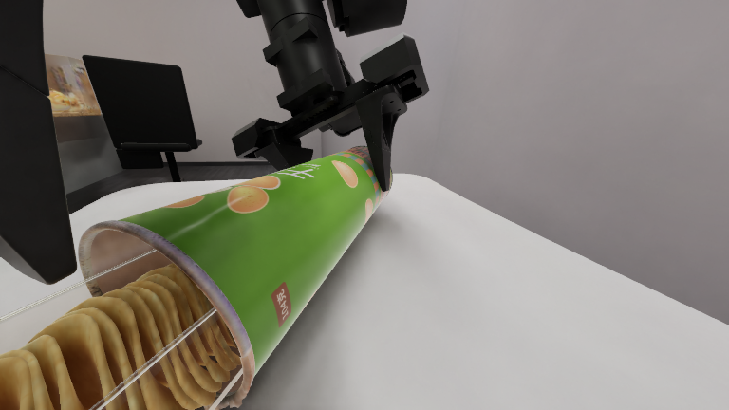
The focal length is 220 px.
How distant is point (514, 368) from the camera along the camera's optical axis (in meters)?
0.10

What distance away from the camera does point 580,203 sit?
1.522 feet

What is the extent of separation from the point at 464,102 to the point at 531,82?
213 millimetres

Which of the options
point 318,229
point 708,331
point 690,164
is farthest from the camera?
point 690,164

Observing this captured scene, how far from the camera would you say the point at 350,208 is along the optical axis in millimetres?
130

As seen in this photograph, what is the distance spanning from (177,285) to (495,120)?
76.3 cm

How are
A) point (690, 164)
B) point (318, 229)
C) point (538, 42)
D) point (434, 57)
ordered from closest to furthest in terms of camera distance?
point (318, 229) < point (690, 164) < point (538, 42) < point (434, 57)

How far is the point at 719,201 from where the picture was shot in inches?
12.39

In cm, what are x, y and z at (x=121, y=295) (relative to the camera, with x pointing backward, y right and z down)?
(-6.3, -7.0, 2.6)

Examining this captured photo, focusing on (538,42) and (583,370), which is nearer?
(583,370)

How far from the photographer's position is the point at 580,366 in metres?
0.10

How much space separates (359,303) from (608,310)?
158 mm

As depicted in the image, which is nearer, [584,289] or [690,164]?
[584,289]

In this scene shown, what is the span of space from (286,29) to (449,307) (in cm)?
23.8

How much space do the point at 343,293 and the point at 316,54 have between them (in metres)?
0.18

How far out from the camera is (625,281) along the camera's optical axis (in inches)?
6.59

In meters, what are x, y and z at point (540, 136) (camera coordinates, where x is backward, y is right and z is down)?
(-0.525, 0.422, -0.165)

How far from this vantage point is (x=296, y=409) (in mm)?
83

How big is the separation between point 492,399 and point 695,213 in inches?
20.41

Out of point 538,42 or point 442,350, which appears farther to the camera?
point 538,42

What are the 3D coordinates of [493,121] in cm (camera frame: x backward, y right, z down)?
(-63.9, 37.5, -24.5)

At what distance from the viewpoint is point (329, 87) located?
0.18m

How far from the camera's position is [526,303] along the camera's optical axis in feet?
0.46
